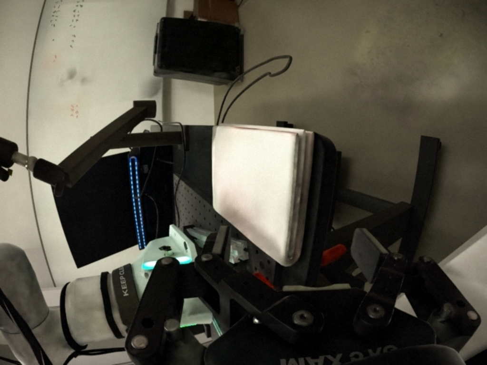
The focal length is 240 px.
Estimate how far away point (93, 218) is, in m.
0.615
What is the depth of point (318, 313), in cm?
6.5
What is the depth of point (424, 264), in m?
0.095
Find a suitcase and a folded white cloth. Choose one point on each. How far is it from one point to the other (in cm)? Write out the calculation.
Suitcase: pixel (209, 64), depth ≈ 153.2 cm
Folded white cloth: pixel (279, 173), depth ≈ 20.4 cm
Offset across the image ≈ 87.1 cm
Depth offset = 153.2 - 20.4 = 132.8 cm
Distance = √(offset across the image² + depth offset²) = √(87.1² + 132.8²) = 158.8 cm
